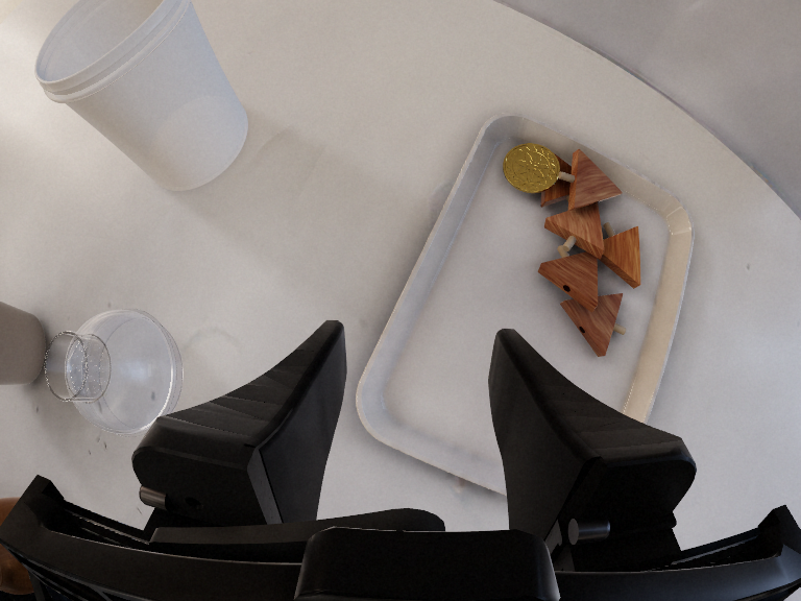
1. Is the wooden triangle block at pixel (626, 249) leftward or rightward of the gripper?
right
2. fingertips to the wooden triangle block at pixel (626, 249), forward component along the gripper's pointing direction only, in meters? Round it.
0.14 meters
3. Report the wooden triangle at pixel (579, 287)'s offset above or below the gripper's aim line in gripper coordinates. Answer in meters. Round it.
0.03 meters down
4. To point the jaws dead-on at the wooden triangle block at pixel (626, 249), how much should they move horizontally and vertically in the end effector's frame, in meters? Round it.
0.14 meters to the right and 0.01 meters down
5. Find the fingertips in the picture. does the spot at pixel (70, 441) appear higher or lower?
lower
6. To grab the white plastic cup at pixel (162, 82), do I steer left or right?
left
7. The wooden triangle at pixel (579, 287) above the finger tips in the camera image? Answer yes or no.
yes
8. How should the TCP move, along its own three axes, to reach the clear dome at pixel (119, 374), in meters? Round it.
0.17 meters to the left, 0.05 meters down and 0.04 meters forward
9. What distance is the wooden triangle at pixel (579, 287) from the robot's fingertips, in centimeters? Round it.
15 centimeters
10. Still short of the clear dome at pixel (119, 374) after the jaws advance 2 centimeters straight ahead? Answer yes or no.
yes
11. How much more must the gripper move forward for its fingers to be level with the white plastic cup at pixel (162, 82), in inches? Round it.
4 inches
